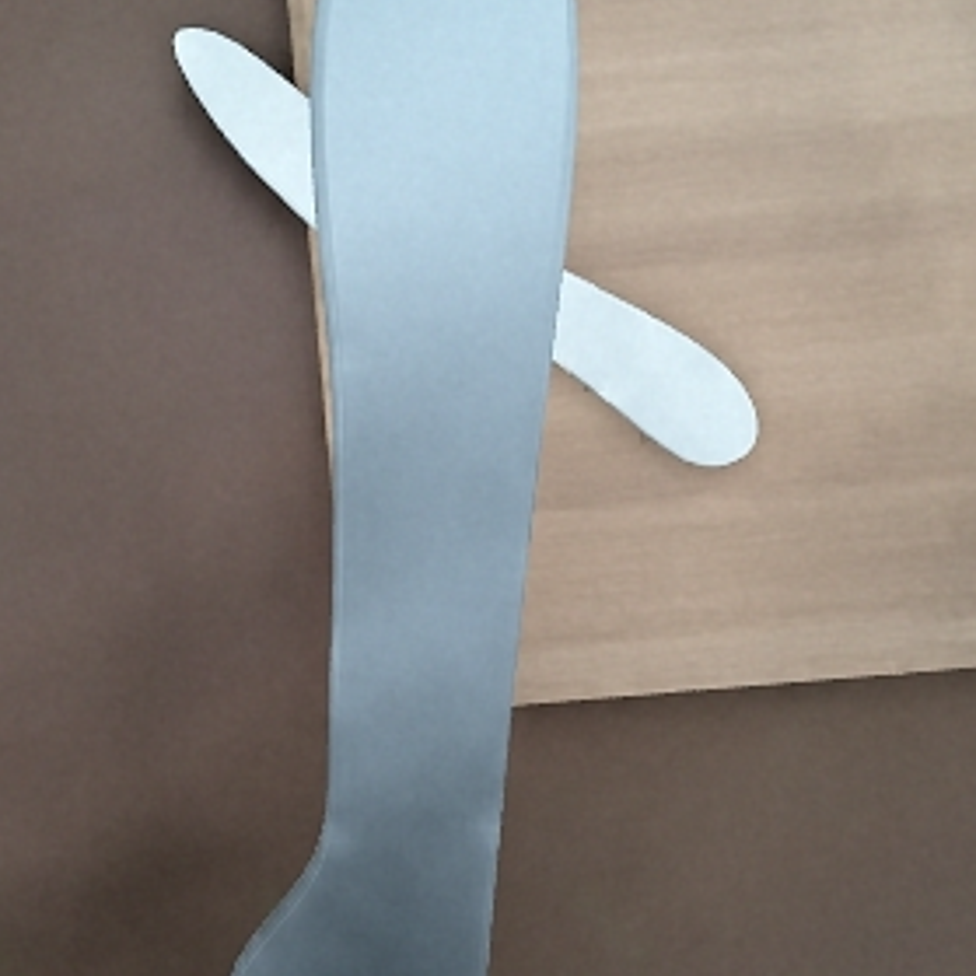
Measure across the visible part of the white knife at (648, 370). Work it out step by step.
Real size ≈ 2.5 cm
Edge pixels: (619, 410), (678, 331)
Apparent size = √((678 − 619)² + (410 − 331)²) = 99 px
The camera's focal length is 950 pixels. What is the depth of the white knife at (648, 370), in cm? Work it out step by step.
Depth = focal length × real size ÷ apparent size = 950 × 2.5 ÷ 99 = 24.0 cm
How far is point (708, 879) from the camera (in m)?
0.274
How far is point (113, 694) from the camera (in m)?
0.271
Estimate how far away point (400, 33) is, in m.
0.087
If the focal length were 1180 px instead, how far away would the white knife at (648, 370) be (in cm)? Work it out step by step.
Depth = focal length × real size ÷ apparent size = 1180 × 2.5 ÷ 99 = 29.8 cm
